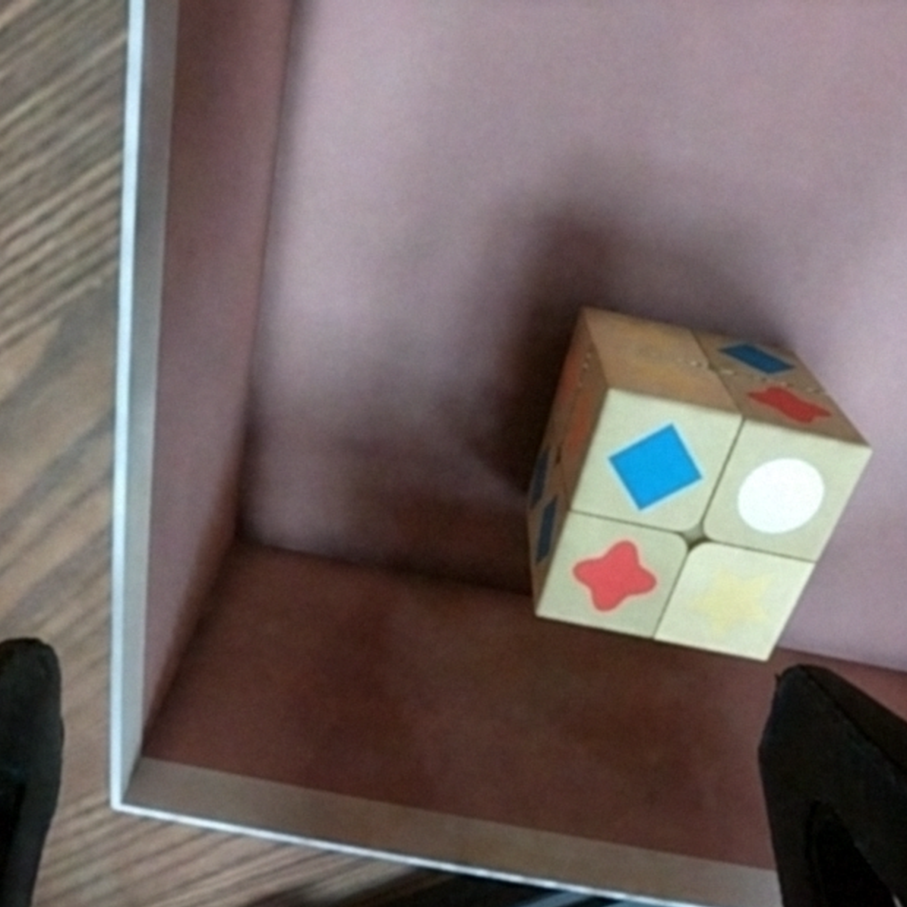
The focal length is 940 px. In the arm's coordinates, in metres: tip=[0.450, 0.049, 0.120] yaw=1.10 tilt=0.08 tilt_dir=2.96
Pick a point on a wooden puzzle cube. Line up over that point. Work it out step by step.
Wooden puzzle cube: pixel (683, 429)
Where the gripper would land: (450, 324)
Gap right in the image ≈ 0.042 m
Gap up in the image ≈ 0.000 m
Image right, in the arm's axes = (cos(yaw), sin(yaw)) = (cos(1.10), sin(1.10)) = (0.454, 0.891)
Image up, in the arm's axes = (-sin(yaw), cos(yaw)) = (-0.891, 0.454)
Move = gap right × image right + gap up × image up = 0.042 × (0.454, 0.891) + 0.000 × (-0.891, 0.454) = (0.019, 0.037) m
New position = tip + move = (0.450, 0.049) + (0.019, 0.037) = (0.469, 0.086) m
Length of the move = √(0.019² + 0.037²) = 0.042 m
Lined up before the move (within 0.02 m)? 0.042 ≥ 0.02, so no
